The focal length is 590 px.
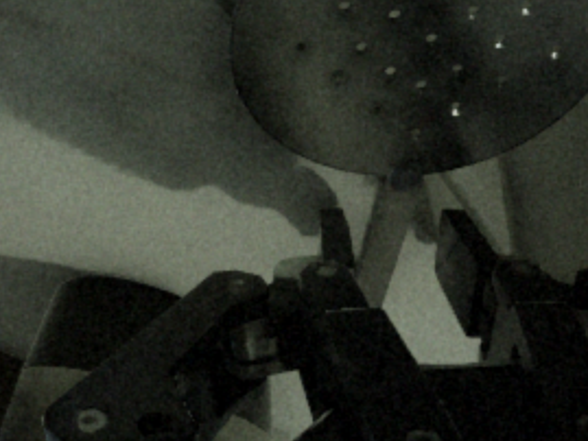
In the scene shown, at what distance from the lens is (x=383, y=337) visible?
0.10m

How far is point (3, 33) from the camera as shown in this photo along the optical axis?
0.12 m

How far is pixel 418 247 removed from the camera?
0.606ft

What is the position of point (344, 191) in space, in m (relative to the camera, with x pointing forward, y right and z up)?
(0.159, 0.014, 0.008)

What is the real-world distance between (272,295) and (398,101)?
5.2 cm

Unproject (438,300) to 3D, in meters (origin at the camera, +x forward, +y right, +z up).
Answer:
(0.221, 0.055, -0.031)

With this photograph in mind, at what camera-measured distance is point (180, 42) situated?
0.12 metres

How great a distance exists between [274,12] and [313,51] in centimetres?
1.4

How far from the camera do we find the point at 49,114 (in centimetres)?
13.9

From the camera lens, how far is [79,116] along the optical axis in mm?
139

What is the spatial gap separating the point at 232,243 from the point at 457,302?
0.249 feet

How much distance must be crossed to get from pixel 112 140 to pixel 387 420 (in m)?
0.10

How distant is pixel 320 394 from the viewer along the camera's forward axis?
109 millimetres

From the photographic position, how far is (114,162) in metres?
0.15

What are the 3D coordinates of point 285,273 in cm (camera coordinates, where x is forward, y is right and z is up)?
(13.6, -0.2, -1.2)

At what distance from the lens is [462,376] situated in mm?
97
